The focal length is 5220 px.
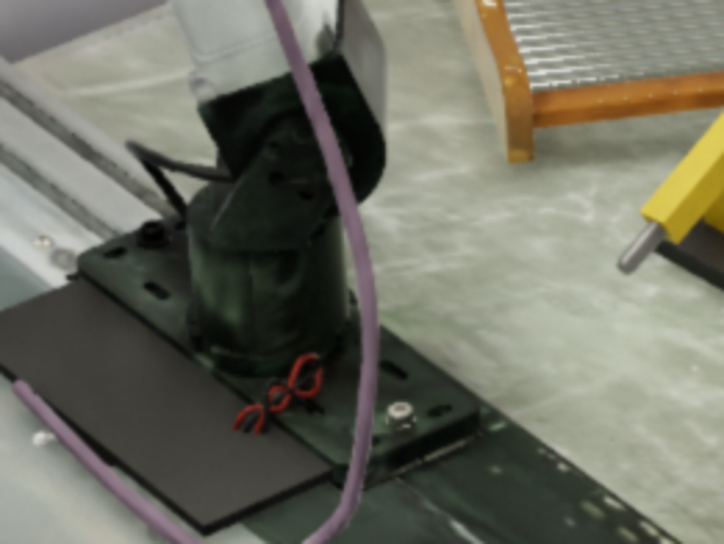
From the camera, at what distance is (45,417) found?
207.6 centimetres

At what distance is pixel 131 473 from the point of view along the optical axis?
6.726 feet

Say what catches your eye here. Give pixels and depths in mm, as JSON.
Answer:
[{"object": "shelf rack", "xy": [669, 9], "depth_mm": 2301}]

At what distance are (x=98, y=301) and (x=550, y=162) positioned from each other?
220 millimetres

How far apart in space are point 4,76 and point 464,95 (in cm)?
20.7

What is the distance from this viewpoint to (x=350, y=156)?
2.035 metres

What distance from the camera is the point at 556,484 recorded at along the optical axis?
6.693ft

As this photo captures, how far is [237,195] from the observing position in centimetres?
203.7

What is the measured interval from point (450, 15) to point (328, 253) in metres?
0.307

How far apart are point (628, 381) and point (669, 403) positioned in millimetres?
23

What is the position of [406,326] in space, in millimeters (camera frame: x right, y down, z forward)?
(18, 22, 2144)

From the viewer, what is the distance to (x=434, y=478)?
2047 mm

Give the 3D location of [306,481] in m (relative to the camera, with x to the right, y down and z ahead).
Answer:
(-0.022, 0.081, 2.036)

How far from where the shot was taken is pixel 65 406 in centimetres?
208.8

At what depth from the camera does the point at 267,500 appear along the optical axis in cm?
202.8
